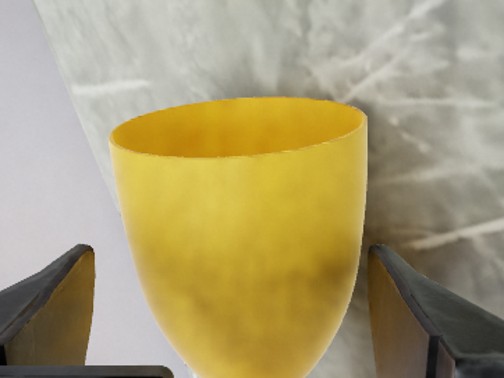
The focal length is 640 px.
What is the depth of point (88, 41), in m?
0.310
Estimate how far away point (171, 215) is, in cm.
17.8
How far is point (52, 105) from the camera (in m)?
0.329
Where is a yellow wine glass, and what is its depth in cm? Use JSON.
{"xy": [206, 235], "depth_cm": 17.7}
